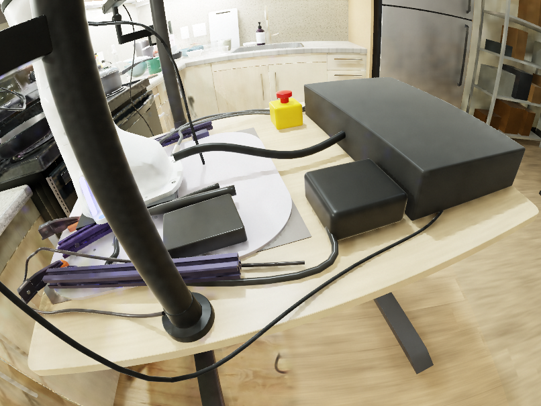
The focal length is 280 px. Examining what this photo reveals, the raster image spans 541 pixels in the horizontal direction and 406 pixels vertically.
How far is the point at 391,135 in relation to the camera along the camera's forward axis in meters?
0.415

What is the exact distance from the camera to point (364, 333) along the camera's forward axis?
102.8cm

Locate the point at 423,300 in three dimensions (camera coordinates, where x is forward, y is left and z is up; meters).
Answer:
(1.097, -0.691, -0.441)

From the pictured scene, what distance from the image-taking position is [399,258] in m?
0.336

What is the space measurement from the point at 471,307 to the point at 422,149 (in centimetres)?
110.0

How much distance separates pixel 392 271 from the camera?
322 mm

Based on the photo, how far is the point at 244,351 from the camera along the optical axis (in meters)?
1.032

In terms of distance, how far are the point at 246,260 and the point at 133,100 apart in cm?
99.3

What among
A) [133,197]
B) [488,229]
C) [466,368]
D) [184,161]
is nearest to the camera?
[133,197]

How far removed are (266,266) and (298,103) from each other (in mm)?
458

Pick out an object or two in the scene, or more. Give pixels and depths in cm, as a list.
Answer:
- dark grey box (480,162): 34.7 cm
- small black box (368,189): 37.3 cm

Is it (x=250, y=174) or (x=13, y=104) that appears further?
(x=13, y=104)

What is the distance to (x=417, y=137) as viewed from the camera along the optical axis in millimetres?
406

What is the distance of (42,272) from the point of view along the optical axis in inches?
13.87

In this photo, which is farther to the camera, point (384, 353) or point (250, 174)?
point (384, 353)

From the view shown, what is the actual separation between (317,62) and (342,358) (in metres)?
1.804

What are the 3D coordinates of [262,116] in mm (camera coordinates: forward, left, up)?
(786, 27, 249)

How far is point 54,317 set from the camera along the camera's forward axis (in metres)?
0.321
